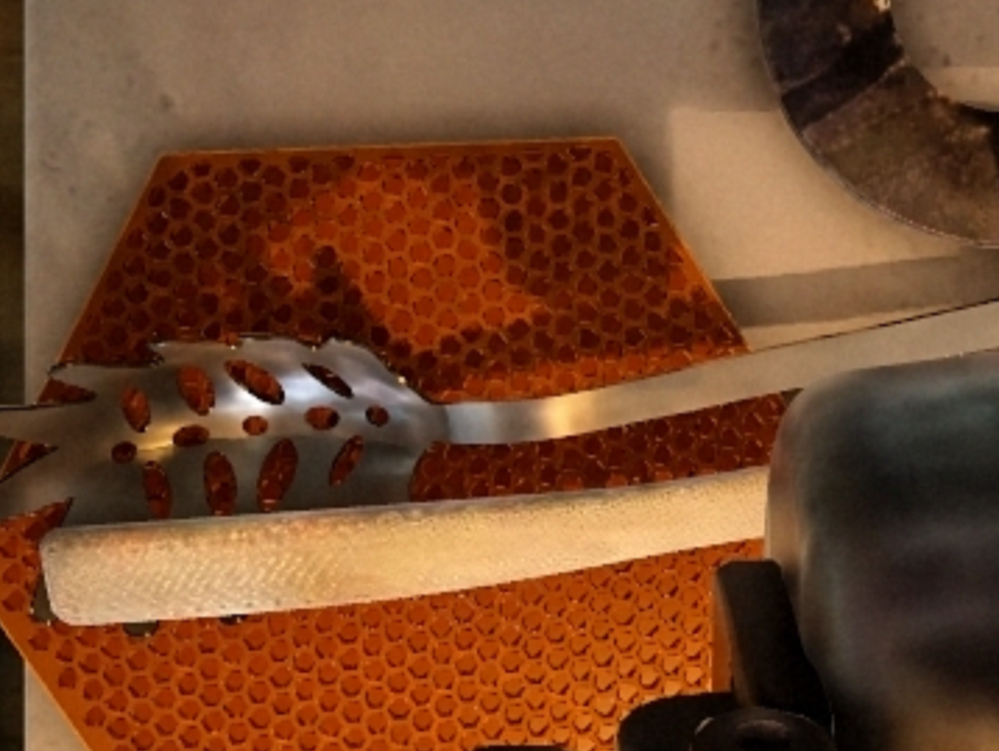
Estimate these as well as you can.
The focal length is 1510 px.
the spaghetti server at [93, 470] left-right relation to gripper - left
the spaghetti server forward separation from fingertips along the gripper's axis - 151 mm
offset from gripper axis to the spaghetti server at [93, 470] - 131 mm left, 31 mm down
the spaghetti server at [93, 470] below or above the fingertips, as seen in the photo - above
